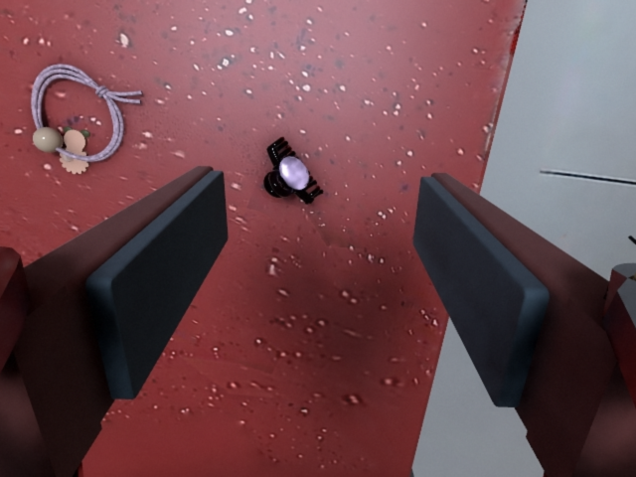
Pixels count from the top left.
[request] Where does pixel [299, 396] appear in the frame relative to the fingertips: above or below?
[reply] below
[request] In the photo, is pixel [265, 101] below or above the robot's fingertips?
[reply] above
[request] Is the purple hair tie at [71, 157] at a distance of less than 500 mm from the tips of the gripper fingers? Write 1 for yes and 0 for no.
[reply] 1
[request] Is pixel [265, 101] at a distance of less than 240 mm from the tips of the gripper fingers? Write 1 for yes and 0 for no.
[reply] 1
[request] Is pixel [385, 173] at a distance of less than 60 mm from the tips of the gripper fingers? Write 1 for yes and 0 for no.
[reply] 0
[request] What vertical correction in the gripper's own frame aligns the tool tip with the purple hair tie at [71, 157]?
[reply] down 13 mm
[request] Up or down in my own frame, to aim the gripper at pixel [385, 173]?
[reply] down
